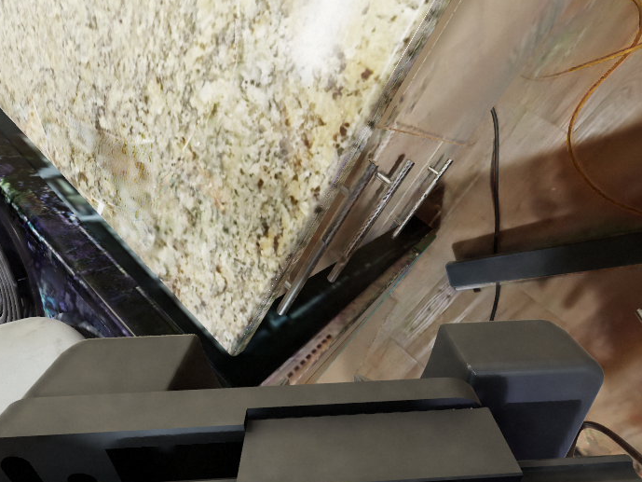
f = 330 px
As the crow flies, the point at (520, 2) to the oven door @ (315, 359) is 50 cm.
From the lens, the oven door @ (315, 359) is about 40 cm away.
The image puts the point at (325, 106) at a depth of 23 cm.
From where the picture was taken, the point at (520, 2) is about 40 cm away.
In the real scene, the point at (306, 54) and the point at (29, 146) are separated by 43 cm, point to point.
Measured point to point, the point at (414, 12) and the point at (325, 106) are 7 cm apart.
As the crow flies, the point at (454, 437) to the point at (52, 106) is 53 cm.
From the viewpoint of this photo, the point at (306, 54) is 23 cm away.
